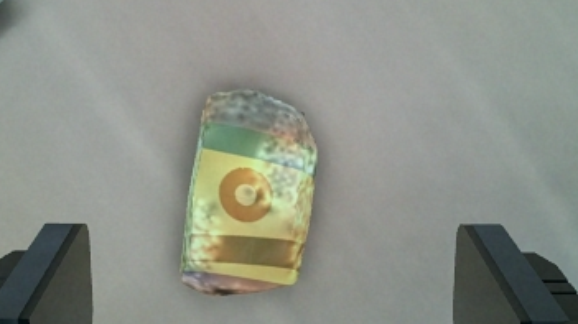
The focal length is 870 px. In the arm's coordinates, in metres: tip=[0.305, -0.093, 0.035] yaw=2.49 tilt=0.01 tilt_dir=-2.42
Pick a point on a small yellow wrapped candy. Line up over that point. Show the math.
Small yellow wrapped candy: at (246, 234)
Where the gripper would land: (269, 124)
Gap right in the picture ≈ -0.007 m
Gap up in the picture ≈ -0.033 m
Picture right, in the arm's axes = (cos(yaw), sin(yaw)) = (cos(2.49), sin(2.49)) = (-0.795, 0.606)
Picture up, in the arm's axes = (-sin(yaw), cos(yaw)) = (-0.606, -0.795)
Move = gap right × picture right + gap up × picture up = -0.007 × (-0.795, 0.606) + (-0.033) × (-0.606, -0.795) = (0.026, 0.022) m
Target = tip + move = (0.305, -0.093) + (0.026, 0.022) = (0.331, -0.071) m
Distance to move = √(0.026² + 0.022²) = 0.034 m
Lined up to begin with (within 0.02 m)? 0.034 ≥ 0.02, so no
